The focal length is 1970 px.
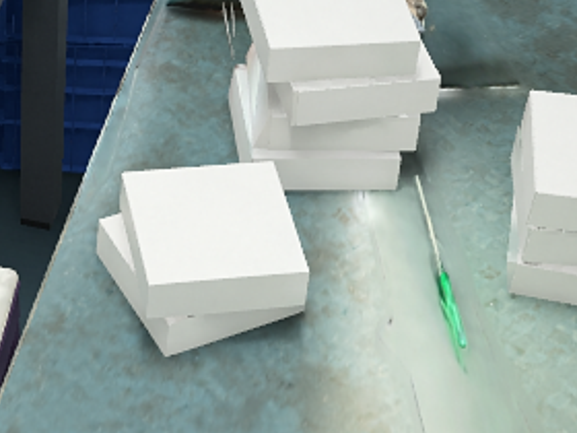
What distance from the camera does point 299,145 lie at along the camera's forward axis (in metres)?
2.205

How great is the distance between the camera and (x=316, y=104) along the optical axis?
7.051ft

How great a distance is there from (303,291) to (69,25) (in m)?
1.211

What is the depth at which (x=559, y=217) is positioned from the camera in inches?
81.58

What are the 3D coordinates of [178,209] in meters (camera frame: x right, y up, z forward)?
(-0.114, 0.007, 2.051)

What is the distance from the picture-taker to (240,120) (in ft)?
7.440

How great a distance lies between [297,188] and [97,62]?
39.66 inches

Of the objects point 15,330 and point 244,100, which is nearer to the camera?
point 244,100

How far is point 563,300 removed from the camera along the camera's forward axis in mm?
2150

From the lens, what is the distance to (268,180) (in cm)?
209.8

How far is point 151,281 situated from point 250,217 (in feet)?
0.466

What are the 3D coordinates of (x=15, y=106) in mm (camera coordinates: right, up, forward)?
(-447, 181, 3213)

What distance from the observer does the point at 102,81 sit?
320.4 centimetres

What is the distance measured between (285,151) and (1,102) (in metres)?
1.153

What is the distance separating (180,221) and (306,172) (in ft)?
0.759

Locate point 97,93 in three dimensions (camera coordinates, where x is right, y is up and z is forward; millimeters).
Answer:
(-310, 200, 3205)

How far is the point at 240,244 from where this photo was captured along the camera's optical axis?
2.022 m

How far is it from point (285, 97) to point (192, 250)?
0.810 feet

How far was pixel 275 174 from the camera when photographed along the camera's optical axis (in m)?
2.106
